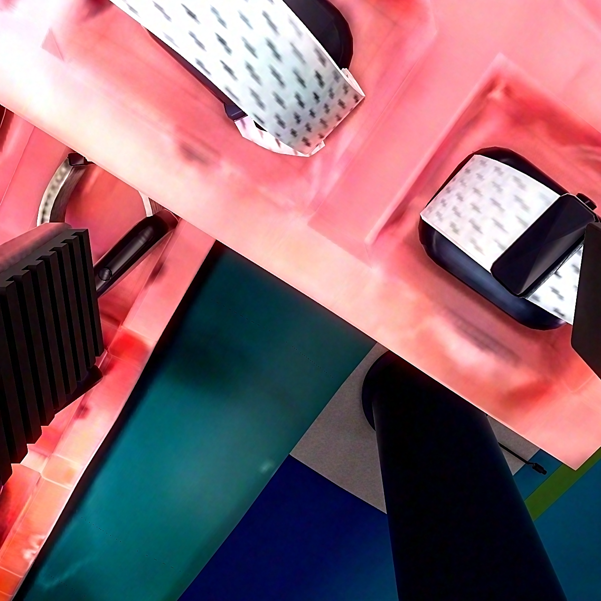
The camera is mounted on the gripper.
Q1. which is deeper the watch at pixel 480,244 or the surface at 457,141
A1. the surface at 457,141

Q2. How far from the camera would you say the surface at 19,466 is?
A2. 384 millimetres

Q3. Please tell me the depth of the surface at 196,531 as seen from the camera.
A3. 419 millimetres

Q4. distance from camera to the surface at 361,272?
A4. 171 millimetres

